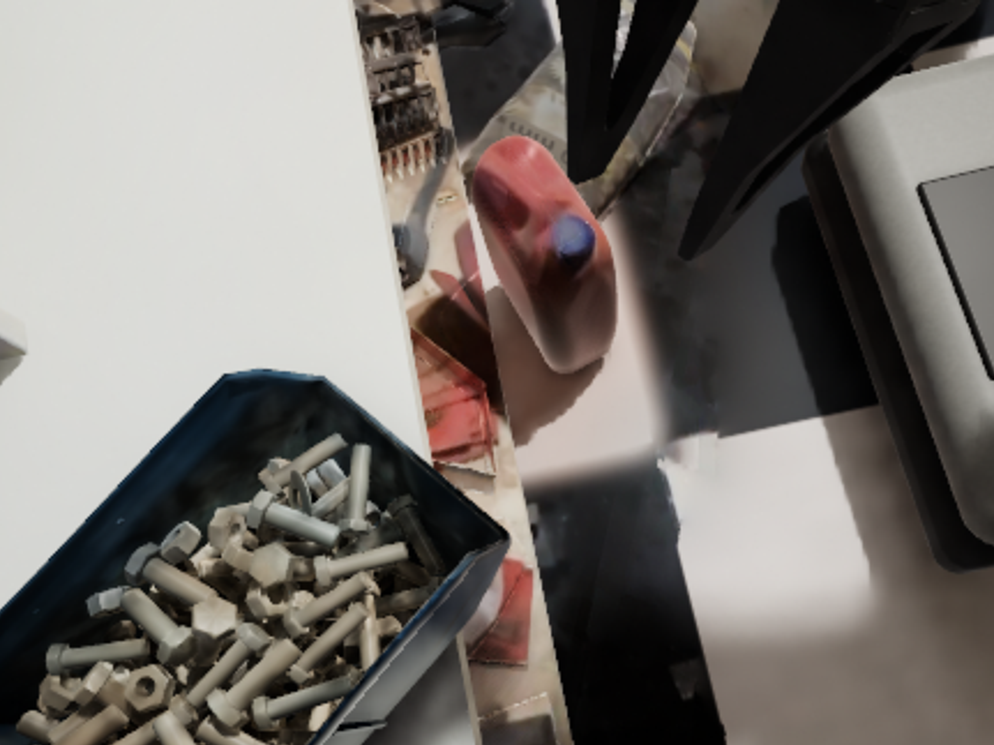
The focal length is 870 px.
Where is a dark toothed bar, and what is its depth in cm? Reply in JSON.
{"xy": [386, 146], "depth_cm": 102.1}
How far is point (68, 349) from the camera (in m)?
0.38
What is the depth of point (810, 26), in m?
0.15
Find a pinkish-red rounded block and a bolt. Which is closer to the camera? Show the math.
Pinkish-red rounded block: at (543, 229), depth ≈ 76.6 cm
Bolt: at (63, 663), depth ≈ 28.4 cm
Compare the depths: 28.4 < 76.6
Closer: bolt
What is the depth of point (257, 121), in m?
0.40
